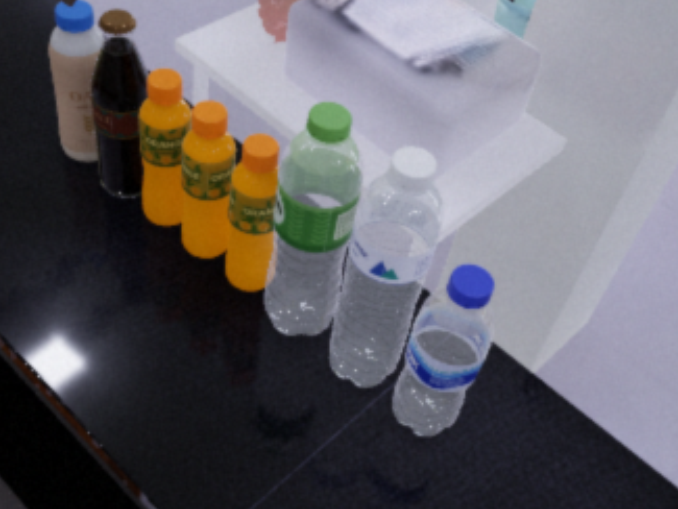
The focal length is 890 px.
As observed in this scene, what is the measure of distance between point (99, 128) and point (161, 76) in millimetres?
99

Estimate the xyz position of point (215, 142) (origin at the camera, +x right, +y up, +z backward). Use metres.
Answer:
(-0.100, 0.091, -0.722)

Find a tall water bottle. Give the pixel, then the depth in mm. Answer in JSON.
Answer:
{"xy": [391, 299], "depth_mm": 652}

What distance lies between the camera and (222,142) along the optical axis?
0.726 m

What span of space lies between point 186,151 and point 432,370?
26.9 centimetres

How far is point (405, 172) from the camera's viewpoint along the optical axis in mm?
580

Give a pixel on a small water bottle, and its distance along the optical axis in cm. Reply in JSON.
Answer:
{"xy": [457, 338], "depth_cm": 62.2}

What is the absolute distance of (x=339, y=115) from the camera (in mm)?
618

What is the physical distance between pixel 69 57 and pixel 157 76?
4.15 inches

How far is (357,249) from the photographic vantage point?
0.632 m

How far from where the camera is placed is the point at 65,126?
846 millimetres

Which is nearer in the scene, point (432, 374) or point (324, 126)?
point (324, 126)

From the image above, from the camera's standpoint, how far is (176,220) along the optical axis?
83.1 centimetres

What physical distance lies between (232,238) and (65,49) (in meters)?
0.225

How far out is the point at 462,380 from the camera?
0.656m

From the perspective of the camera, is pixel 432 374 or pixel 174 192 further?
pixel 174 192

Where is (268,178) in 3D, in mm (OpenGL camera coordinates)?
(-56, 61, -705)

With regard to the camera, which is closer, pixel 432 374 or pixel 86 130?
pixel 432 374

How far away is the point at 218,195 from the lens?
29.70 inches
